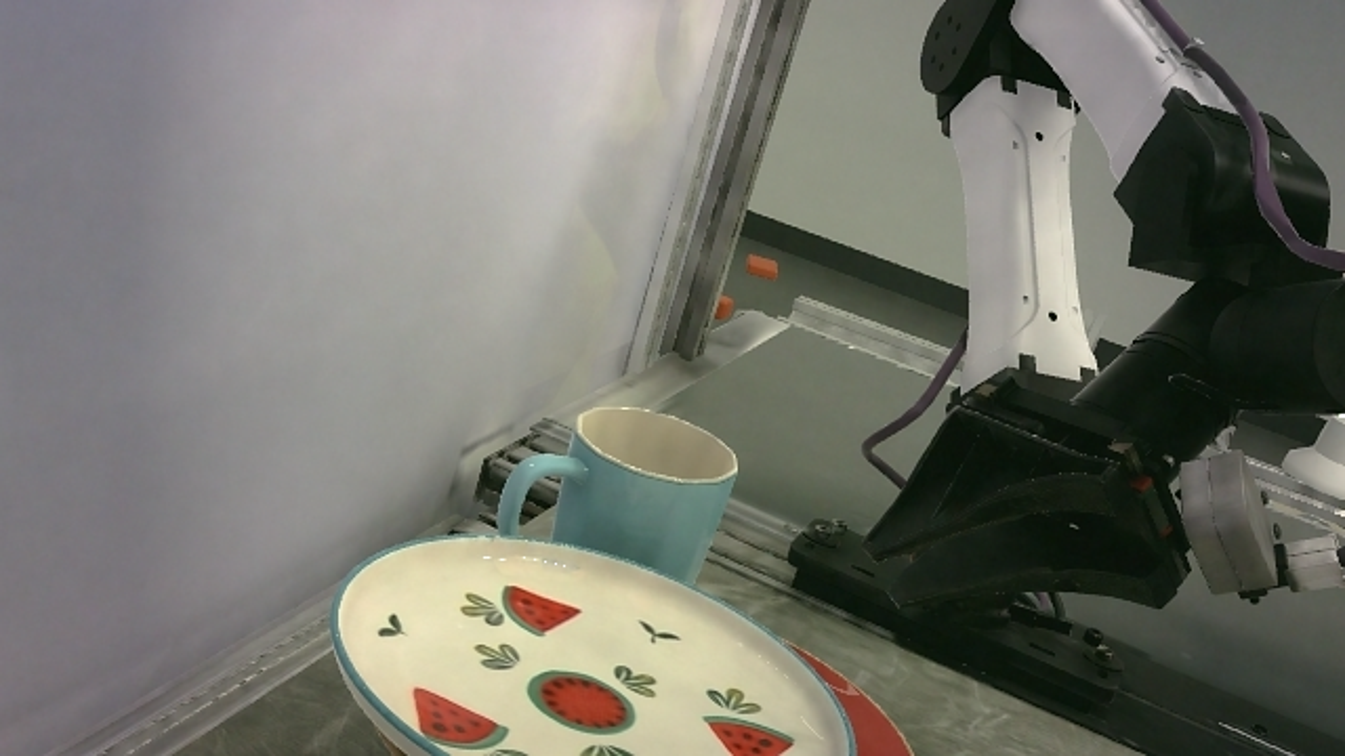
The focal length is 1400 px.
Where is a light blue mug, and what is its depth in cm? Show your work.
Pixel: (652, 511)
Edge pixels: (525, 459), (722, 511)
Apparent size = √((722 - 525)² + (511 - 459)²) = 204 px
True size ≈ 10.1 cm
Depth = focal length × true size / apparent size = 1400 × 10.1 / 204 = 69.3 cm
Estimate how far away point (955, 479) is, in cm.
63.2
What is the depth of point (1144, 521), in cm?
58.7
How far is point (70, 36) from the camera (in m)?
0.458
